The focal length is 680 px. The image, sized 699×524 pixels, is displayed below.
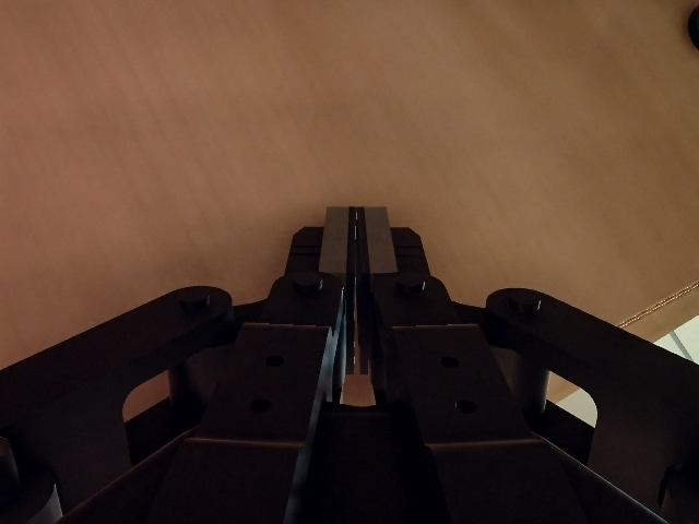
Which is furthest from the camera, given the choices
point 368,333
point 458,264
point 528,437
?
point 458,264

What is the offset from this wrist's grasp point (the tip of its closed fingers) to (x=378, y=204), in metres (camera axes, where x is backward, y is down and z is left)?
(-0.022, -0.014, -0.006)

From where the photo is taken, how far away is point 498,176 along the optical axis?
0.592 feet

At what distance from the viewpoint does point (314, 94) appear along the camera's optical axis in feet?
0.604

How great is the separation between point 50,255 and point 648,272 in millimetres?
150

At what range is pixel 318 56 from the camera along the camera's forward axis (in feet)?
0.618

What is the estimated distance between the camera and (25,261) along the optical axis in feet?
0.530

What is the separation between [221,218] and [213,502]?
11.6 cm

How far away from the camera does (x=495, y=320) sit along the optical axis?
106 millimetres

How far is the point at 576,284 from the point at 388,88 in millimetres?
73

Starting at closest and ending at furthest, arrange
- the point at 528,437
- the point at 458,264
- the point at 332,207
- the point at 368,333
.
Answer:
the point at 528,437, the point at 368,333, the point at 332,207, the point at 458,264

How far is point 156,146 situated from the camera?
175 millimetres

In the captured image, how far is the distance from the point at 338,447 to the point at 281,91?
0.126 m

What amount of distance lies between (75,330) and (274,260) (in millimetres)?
49

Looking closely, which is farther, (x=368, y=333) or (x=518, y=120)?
(x=518, y=120)

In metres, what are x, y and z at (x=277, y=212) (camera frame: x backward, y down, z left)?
(-0.171, -0.013, 0.018)

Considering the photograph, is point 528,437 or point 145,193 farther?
point 145,193

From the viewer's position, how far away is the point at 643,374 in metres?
0.092

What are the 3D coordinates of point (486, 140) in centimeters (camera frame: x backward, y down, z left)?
(-18.4, -3.3, -3.7)

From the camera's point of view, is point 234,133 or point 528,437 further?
point 234,133

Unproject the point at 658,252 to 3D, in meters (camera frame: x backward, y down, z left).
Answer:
(-0.177, -0.002, -0.081)

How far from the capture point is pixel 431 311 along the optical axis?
0.107m

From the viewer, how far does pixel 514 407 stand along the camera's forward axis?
7.7 cm

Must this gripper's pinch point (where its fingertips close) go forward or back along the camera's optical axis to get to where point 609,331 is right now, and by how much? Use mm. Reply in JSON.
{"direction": "back", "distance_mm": 51}

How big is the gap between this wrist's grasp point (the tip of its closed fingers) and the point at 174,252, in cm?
4.6

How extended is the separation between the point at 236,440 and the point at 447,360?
0.097ft

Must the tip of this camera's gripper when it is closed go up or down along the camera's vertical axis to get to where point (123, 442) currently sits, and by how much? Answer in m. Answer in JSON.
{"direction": "down", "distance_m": 0.027}
